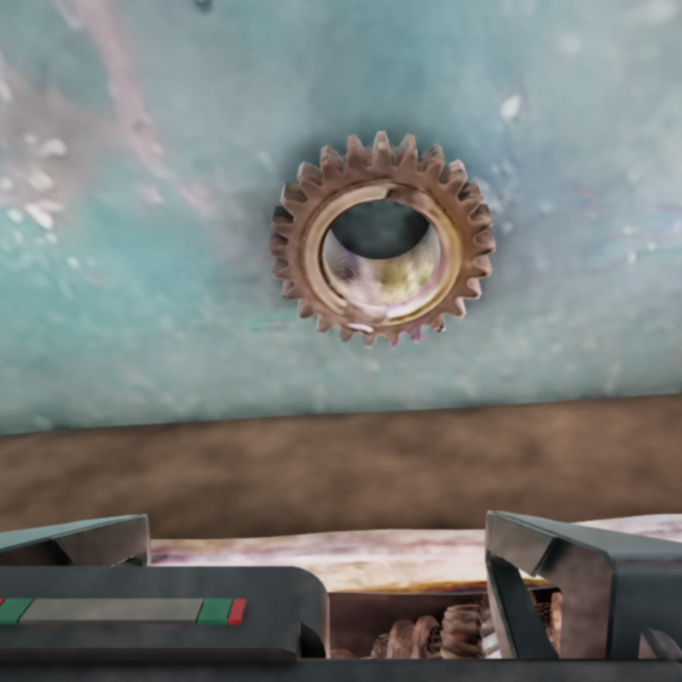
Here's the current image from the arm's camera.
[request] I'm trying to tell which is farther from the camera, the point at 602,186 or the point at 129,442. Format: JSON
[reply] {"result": "point at 129,442"}
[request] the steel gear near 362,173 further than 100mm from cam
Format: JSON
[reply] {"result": true}
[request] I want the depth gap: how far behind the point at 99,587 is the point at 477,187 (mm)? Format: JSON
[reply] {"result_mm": 138}
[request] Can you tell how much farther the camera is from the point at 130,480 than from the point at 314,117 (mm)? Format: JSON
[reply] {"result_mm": 40}
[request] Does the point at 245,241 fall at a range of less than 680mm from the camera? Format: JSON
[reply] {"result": true}
